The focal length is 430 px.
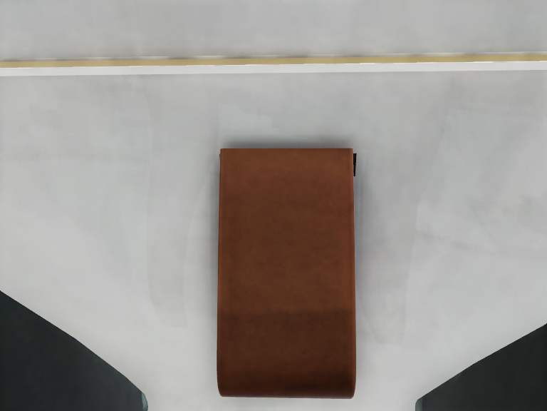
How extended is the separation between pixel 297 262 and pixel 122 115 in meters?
0.035

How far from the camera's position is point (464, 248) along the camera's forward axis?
71 millimetres

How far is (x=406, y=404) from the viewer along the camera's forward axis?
0.084 m

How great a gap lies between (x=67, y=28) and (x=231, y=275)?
0.043 metres

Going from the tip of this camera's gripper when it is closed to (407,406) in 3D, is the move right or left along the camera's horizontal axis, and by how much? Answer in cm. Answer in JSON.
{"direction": "right", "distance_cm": 2.5}

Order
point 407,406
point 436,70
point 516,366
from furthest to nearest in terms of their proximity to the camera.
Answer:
point 407,406
point 436,70
point 516,366

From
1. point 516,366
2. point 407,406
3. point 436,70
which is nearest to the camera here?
point 516,366

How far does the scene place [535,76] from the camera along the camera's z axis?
6.1cm

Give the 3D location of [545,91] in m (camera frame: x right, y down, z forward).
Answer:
(0.039, -0.016, 0.062)

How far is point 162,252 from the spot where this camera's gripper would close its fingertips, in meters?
0.029

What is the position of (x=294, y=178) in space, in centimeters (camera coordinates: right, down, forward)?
(0.3, -0.4, 6.4)

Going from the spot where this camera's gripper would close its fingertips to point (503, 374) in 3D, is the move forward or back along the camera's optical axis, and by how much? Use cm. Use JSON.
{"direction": "back", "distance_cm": 2.5}

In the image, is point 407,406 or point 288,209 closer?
point 288,209

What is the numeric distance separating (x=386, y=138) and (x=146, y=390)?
2.62 inches

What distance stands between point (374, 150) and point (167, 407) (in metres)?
0.065

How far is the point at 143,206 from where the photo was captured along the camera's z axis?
0.070m

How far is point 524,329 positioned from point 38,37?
0.094 meters

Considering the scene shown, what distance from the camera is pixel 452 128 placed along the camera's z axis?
0.064 meters

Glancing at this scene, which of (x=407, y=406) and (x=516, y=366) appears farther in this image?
(x=407, y=406)

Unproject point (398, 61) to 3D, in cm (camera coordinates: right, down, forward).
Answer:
(1.8, -2.1, 6.3)

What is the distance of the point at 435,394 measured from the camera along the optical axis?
0.199 feet

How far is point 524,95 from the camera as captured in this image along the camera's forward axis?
0.062m

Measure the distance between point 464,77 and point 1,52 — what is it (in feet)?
0.225

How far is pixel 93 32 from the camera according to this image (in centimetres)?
6.3

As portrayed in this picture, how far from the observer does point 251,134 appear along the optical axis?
6.5cm

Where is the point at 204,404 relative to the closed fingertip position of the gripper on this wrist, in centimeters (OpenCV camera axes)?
(-1.5, 1.2, 1.8)
